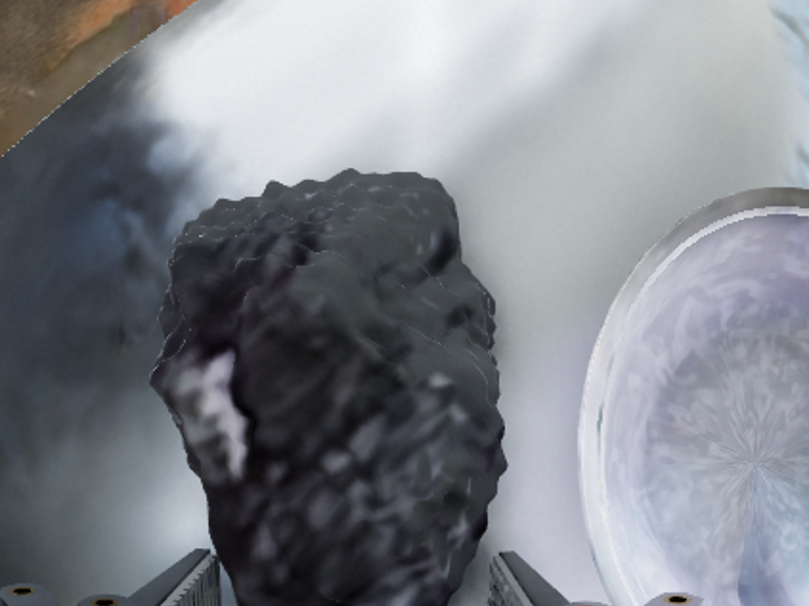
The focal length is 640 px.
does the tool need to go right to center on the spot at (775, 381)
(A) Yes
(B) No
(A)
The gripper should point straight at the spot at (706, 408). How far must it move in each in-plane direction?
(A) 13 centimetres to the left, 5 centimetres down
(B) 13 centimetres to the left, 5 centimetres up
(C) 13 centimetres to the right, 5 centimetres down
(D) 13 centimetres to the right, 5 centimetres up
(D)
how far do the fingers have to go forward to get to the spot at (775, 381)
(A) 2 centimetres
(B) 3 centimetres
(B)
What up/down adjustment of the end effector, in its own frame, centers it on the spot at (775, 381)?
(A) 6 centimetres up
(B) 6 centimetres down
(A)
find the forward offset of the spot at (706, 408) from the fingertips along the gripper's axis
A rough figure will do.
3 centimetres
